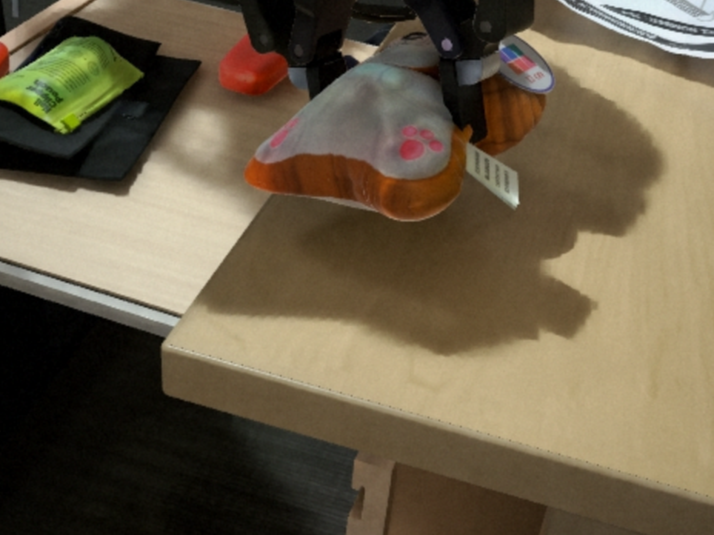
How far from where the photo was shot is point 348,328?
0.409 metres

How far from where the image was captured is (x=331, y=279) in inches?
17.01

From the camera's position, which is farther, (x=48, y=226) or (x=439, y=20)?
(x=48, y=226)

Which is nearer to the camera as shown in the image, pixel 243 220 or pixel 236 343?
pixel 236 343

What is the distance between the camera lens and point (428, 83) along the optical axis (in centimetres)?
42.1

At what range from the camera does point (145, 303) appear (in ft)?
1.717

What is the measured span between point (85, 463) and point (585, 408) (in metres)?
1.050

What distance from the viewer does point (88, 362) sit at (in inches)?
57.74

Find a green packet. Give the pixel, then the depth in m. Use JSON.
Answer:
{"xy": [71, 66], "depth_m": 0.638}

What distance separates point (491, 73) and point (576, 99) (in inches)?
6.89

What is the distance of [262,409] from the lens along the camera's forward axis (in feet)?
1.293

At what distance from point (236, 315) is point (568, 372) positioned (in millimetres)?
131

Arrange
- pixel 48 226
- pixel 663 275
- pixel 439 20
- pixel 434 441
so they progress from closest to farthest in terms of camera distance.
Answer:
pixel 434 441 → pixel 439 20 → pixel 663 275 → pixel 48 226

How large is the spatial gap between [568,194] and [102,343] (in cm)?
111.2

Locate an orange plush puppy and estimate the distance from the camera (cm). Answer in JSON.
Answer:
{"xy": [363, 129], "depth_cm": 40.7}

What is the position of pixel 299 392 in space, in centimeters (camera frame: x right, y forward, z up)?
(-2.1, 38.3, -4.6)

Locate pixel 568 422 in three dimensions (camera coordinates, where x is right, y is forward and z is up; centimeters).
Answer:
(7.7, 37.7, -5.6)

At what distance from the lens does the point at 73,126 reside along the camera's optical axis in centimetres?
61.8

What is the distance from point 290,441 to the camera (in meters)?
1.378
